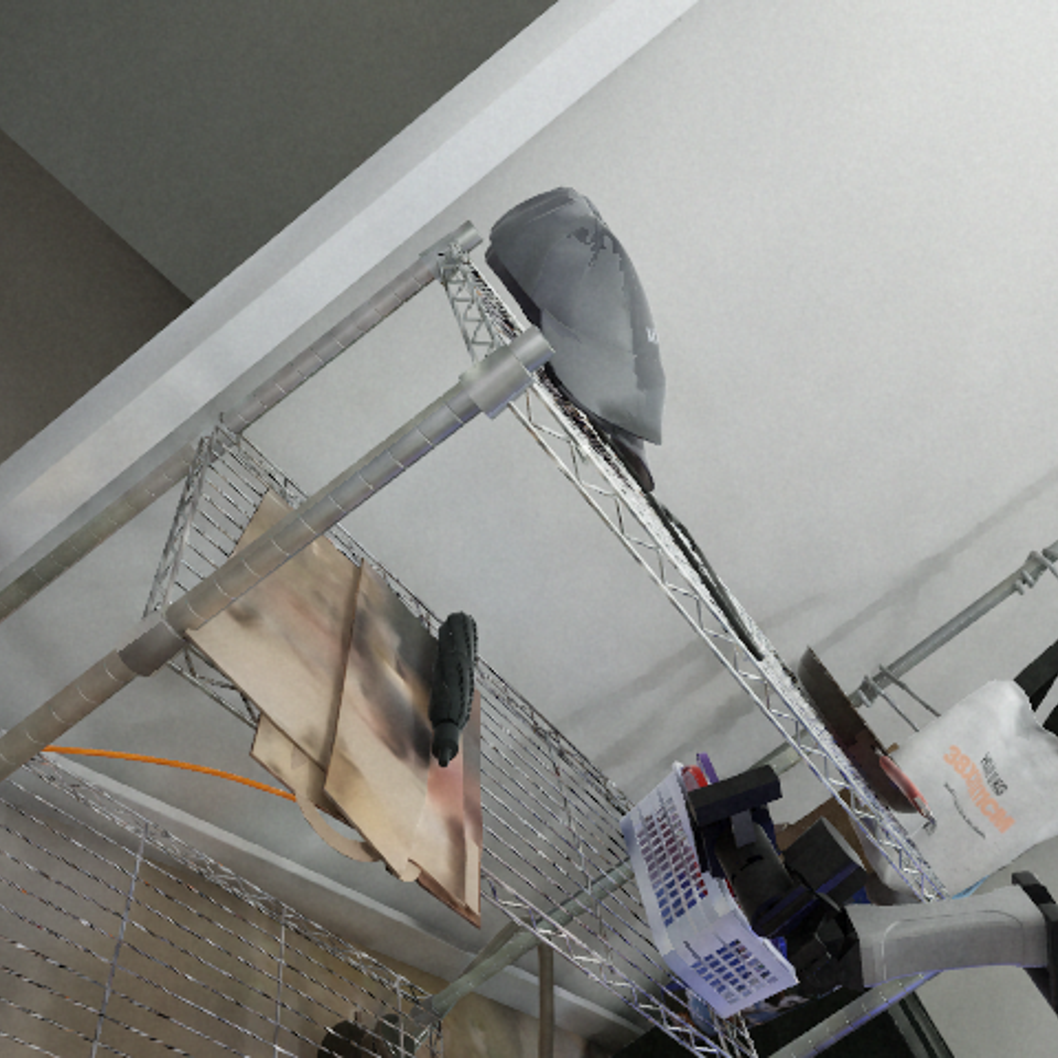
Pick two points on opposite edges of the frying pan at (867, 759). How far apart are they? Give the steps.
Physical size ≈ 22.6 cm
Edges: (798, 661), (912, 813)
Apparent size = √((912 − 798)² + (813 − 661)²) = 190 px
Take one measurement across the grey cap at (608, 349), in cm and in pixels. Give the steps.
Physical size ≈ 24.1 cm
Edges: (534, 196), (653, 442)
Apparent size = √((653 − 534)² + (442 − 196)²) = 273 px
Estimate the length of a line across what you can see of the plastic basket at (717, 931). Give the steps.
Physical size ≈ 27.4 cm
Edges: (639, 802), (750, 1004)
Apparent size = √((750 − 639)² + (1004 − 802)²) = 230 px
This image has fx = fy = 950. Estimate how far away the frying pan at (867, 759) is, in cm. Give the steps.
Distance from the camera = focal length × physical size / apparent size = 950 × 22.6 / 190 = 113.0 cm
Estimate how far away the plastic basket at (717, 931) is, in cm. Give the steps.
Distance from the camera = focal length × physical size / apparent size = 950 × 27.4 / 230 = 113.2 cm
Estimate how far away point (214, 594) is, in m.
0.654
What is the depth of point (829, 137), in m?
1.232
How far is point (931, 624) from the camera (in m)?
1.921
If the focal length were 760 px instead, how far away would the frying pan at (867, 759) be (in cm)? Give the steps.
Distance from the camera = focal length × physical size / apparent size = 760 × 22.6 / 190 = 90.4 cm
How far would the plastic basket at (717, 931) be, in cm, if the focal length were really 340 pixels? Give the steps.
Distance from the camera = focal length × physical size / apparent size = 340 × 27.4 / 230 = 40.5 cm
